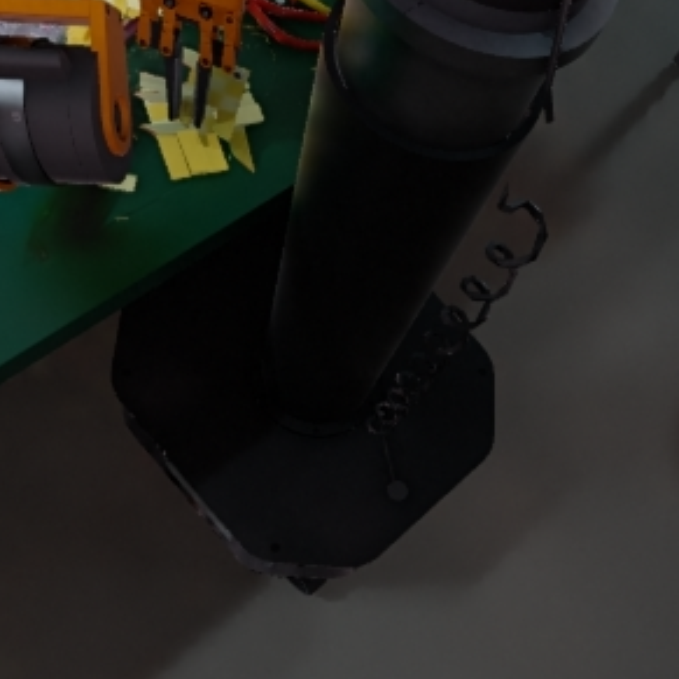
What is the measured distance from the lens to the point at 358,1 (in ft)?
1.466

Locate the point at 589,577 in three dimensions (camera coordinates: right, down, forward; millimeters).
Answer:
(511, 487, 1391)

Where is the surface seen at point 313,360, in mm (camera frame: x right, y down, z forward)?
(-26, 28, 805)

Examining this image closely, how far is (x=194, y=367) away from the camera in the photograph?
1.008 meters

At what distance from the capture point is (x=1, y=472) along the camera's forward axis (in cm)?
129.4

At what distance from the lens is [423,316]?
3.620ft

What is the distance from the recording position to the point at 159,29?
658mm

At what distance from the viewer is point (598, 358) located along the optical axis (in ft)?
5.269

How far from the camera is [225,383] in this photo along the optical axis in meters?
1.006

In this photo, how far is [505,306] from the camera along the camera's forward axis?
1.618m

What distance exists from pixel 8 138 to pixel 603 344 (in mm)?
1494

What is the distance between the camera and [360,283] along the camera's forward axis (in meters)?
0.634

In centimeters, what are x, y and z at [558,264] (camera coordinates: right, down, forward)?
(51.6, -16.5, 169.0)
